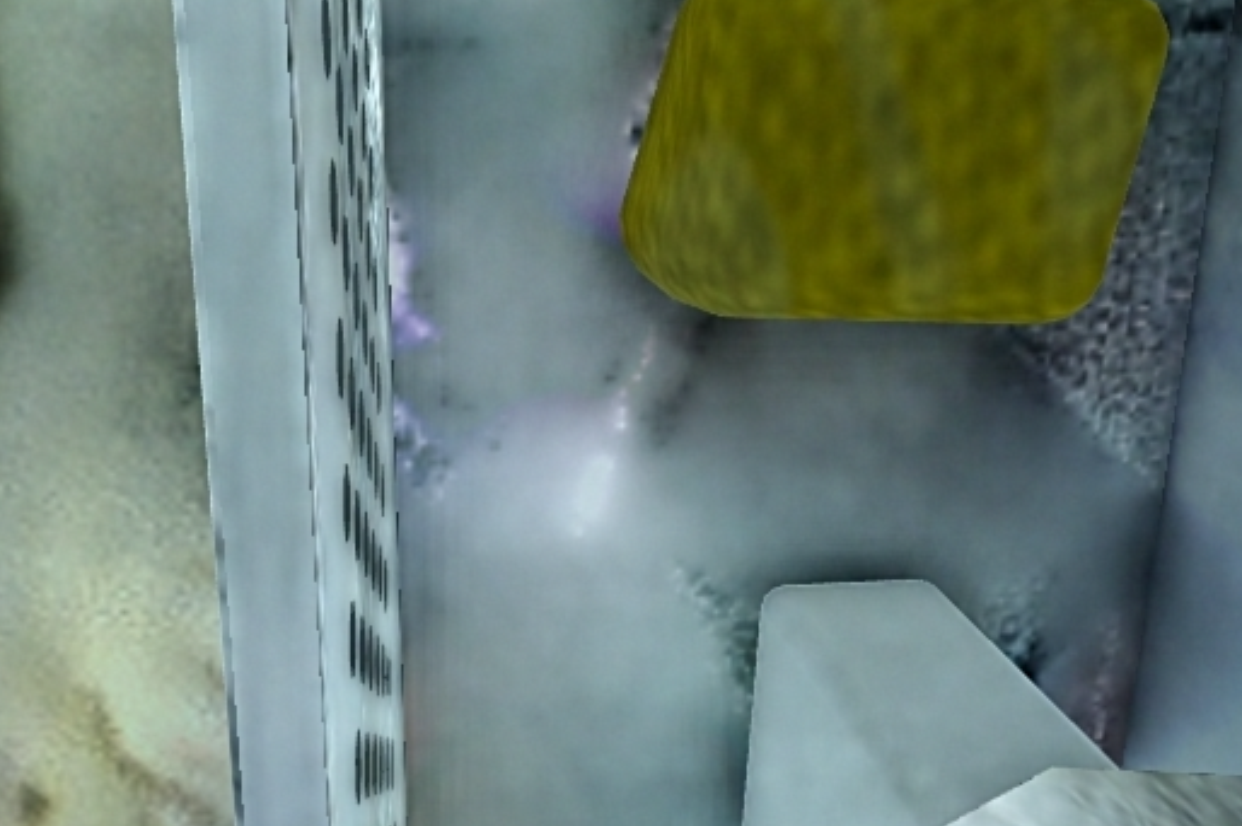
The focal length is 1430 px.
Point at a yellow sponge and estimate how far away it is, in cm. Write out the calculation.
Location: (788, 155)
Edges: (645, 123), (1132, 172)
Size in pixels = sqrt((1132 - 645)**2 + (172 - 123)**2) = 489 px
Actual size ~ 6.4 cm
Distance = focal length * actual size / size in pixels = 1430 * 6.4 / 489 = 18.7 cm
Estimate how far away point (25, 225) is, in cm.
20.2
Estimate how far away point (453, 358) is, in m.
0.214
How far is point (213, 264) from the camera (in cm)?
9.2
